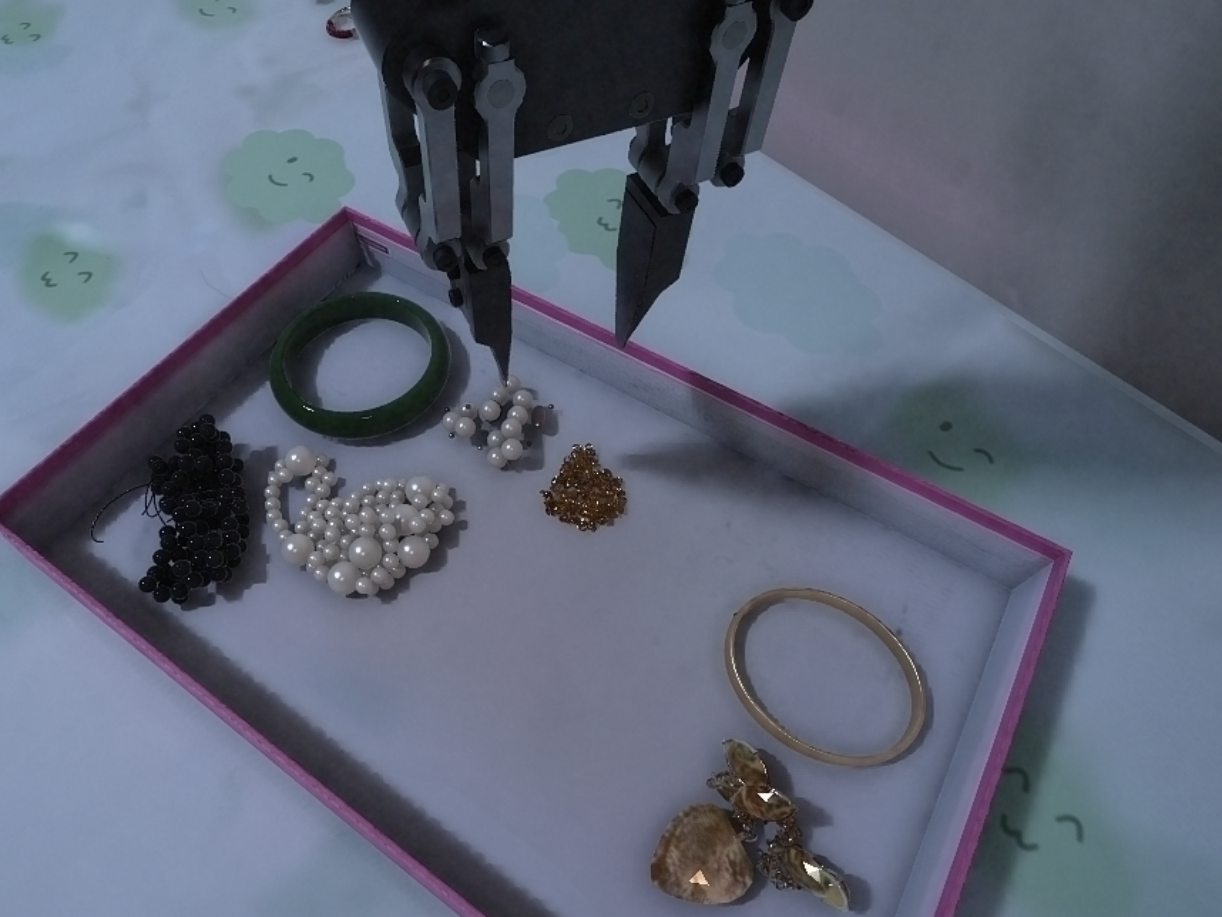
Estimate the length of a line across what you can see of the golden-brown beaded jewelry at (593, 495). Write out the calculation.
Real size ≈ 2.8 cm
Edge pixels: (559, 472), (618, 513)
Size in the image = sqrt((618 - 559)^2 + (513 - 472)^2) = 72 px
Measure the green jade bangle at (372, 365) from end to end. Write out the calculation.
Real size ≈ 7.4 cm
Edge pixels: (269, 365), (449, 365)
Size in the image = 449 - 269 = 180 px
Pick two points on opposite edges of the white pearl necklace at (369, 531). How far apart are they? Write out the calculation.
Real size ≈ 6.8 cm
Edge pixels: (265, 506), (434, 547)
Size in the image = sqrt((434 - 265)^2 + (547 - 506)^2) = 174 px
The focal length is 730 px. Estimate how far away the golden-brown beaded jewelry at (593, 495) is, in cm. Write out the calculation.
Depth = focal length * real size / size in the image = 730 * 2.8 / 72 = 28.4 cm
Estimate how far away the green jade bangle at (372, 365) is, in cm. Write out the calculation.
Depth = focal length * real size / size in the image = 730 * 7.4 / 180 = 30.0 cm
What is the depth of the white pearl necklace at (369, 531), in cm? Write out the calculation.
Depth = focal length * real size / size in the image = 730 * 6.8 / 174 = 28.5 cm
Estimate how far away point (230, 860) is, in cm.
22.5
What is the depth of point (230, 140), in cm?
40.8
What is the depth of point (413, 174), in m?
0.176
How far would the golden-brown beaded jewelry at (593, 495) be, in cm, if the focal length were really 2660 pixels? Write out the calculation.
Depth = focal length * real size / size in the image = 2660 * 2.8 / 72 = 103.4 cm
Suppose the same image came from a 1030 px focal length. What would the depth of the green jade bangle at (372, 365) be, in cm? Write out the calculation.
Depth = focal length * real size / size in the image = 1030 * 7.4 / 180 = 42.3 cm
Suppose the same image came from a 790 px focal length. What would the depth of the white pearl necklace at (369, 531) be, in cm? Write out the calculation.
Depth = focal length * real size / size in the image = 790 * 6.8 / 174 = 30.9 cm
